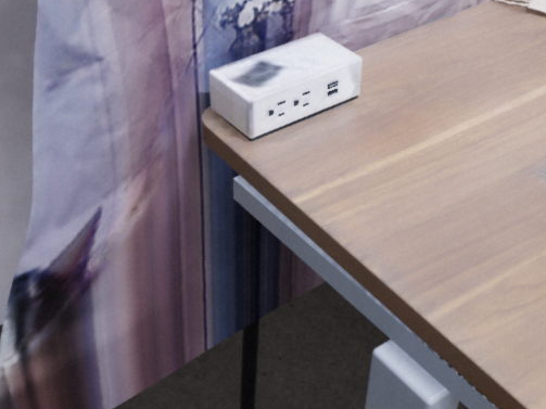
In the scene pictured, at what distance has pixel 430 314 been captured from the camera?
25.52 inches

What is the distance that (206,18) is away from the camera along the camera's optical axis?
0.819 m

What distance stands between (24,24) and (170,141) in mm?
725

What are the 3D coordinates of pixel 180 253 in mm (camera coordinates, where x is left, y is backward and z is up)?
(104, -969, -55)

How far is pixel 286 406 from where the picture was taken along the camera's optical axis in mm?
1640

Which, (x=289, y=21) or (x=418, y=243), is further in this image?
(x=289, y=21)

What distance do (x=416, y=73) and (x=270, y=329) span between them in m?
0.972

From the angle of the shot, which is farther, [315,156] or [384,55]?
[384,55]

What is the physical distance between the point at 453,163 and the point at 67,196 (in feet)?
1.156

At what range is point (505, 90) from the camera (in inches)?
35.26

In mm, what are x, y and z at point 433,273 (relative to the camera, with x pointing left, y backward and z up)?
(-128, -682, -56)

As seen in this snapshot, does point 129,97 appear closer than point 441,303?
No

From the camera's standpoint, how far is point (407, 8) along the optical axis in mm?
976

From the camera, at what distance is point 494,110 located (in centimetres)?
86.7

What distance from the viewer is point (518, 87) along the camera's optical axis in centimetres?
90.1

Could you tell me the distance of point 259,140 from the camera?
82.0cm

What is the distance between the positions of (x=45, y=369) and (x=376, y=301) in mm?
407

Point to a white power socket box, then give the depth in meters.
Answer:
(303, 89), 0.821 meters
